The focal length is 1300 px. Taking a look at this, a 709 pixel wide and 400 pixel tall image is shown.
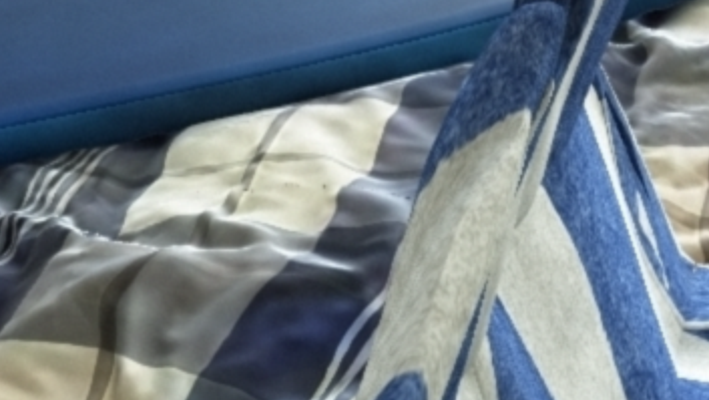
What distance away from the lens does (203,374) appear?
0.637 meters

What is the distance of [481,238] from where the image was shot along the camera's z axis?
7.20 inches

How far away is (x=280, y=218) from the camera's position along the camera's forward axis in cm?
76.7

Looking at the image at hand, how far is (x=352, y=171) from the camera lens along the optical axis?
0.808 metres

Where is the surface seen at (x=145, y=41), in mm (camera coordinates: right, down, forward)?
(-159, -121, 1005)

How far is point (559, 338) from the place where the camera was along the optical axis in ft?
1.510

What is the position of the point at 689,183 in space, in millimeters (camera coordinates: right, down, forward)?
(196, -9, 756)

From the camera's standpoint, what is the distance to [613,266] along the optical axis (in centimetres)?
51.0

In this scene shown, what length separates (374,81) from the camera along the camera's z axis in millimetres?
916

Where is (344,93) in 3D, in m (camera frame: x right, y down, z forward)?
(-0.007, -0.074, 0.912)

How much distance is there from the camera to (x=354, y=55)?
908 millimetres

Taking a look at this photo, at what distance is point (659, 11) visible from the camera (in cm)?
96.3
